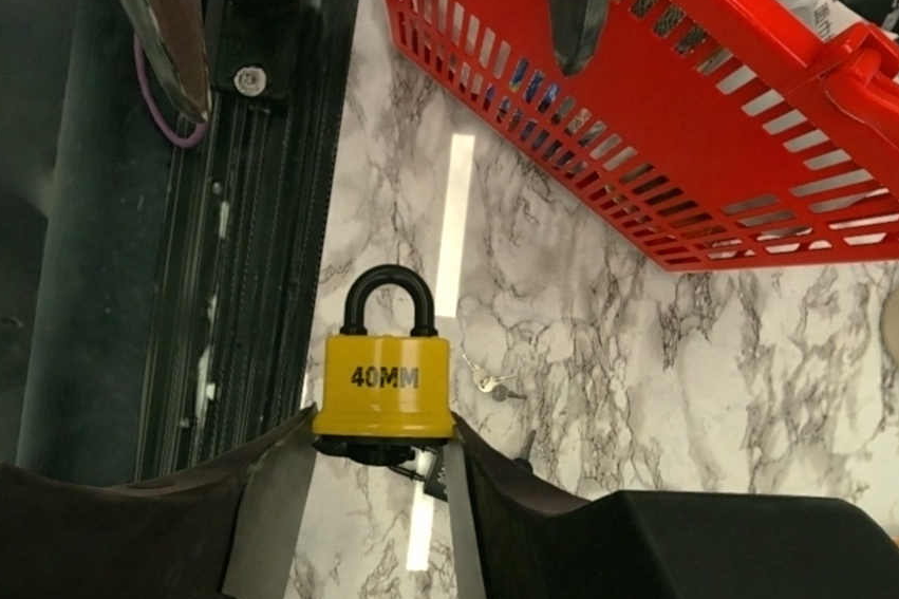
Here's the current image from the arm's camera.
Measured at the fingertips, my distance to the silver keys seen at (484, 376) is 27.1 cm.
